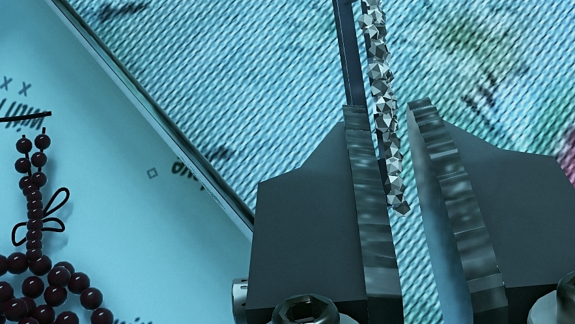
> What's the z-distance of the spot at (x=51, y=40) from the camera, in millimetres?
It's about 240 millimetres away.
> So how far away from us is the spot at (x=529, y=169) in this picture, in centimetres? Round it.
Somewhere near 10 centimetres.
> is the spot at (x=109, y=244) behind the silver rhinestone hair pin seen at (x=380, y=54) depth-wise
yes
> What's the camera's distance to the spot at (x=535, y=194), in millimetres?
Estimated at 92 millimetres.
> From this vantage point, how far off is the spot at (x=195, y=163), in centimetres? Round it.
20 centimetres, roughly.
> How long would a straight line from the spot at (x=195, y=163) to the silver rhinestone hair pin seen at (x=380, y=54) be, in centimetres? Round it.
About 9 centimetres, straight-line.
